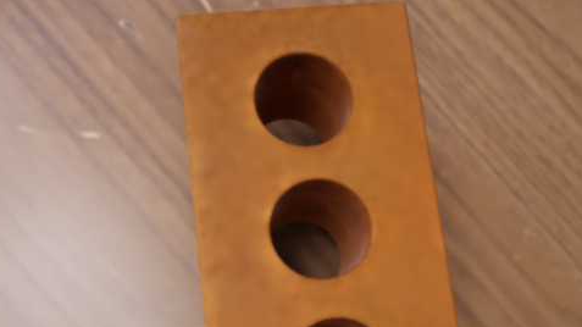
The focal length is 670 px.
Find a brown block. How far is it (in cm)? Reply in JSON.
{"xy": [388, 272], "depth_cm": 13.4}
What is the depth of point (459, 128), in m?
0.20
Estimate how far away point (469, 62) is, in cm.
20.7
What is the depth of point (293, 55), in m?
0.14
